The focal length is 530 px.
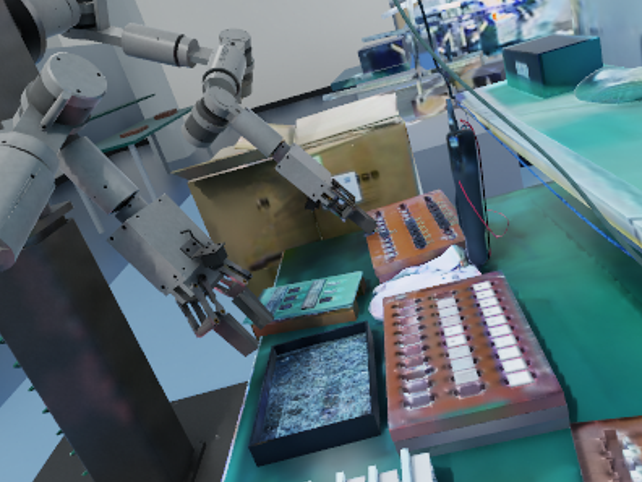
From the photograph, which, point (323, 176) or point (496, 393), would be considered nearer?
point (496, 393)

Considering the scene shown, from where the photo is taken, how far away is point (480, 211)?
2.745 feet

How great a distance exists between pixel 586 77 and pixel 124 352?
0.955 meters

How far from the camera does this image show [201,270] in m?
0.684

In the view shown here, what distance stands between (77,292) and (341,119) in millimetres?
747

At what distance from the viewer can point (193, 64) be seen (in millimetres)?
1252

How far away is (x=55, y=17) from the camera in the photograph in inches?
44.50

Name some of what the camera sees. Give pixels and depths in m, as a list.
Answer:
- brown pad tray (414, 364): 0.667 m
- brown transistor tray (393, 253): 0.988 m
- black box (535, 62): 0.804 m

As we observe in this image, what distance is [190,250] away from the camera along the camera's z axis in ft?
2.207

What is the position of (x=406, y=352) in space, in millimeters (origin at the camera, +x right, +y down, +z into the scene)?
(112, 145, 689)

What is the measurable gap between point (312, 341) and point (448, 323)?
0.229 metres

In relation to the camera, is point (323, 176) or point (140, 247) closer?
point (140, 247)

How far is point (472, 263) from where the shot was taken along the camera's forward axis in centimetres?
87.8

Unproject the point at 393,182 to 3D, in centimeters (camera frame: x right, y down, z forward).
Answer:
(17.8, -14.2, 128.4)

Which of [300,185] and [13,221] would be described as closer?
[13,221]

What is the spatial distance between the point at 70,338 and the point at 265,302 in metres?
0.330

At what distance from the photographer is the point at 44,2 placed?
1.110 metres

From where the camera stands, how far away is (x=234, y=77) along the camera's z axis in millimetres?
1042
